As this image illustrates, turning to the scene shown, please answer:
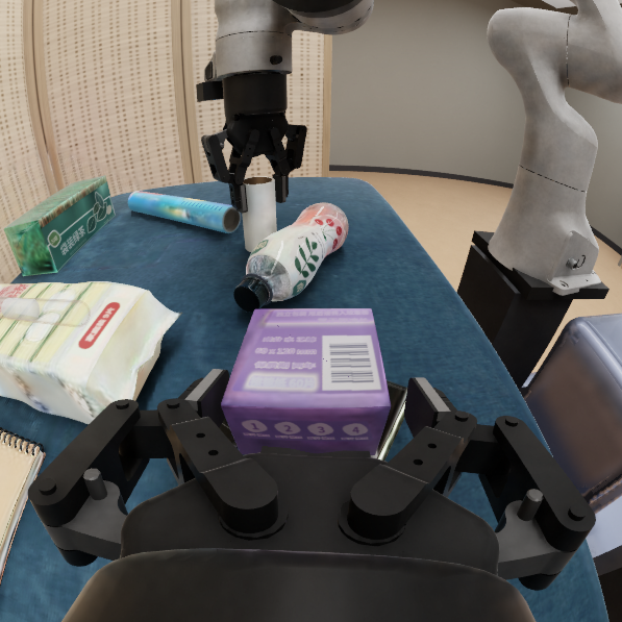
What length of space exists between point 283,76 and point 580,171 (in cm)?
38.2

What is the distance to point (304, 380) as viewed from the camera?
0.133 meters

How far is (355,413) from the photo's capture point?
0.123 metres

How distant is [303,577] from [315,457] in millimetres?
61

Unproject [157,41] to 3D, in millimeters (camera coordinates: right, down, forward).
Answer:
(-479, -858, 658)

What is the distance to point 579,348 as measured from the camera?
280 mm

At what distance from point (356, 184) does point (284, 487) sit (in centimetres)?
74.1

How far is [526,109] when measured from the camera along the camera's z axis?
0.966 ft

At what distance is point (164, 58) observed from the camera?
70.6 cm

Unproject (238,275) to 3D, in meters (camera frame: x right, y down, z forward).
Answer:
(-0.089, -0.043, 0.378)

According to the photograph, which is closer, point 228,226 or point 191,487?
point 191,487

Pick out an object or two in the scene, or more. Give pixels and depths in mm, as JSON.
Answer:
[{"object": "blue cling film roll", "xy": [200, 212], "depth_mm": 465}, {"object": "plastic bottle", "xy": [321, 227], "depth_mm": 361}]

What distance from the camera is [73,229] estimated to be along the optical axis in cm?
43.0

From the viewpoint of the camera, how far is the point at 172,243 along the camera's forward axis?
45.5 cm

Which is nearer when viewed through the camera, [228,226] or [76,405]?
[76,405]

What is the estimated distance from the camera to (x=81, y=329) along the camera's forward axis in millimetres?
189

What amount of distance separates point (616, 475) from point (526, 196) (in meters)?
0.366

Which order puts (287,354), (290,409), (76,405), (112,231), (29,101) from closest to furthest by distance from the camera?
(290,409)
(287,354)
(76,405)
(112,231)
(29,101)
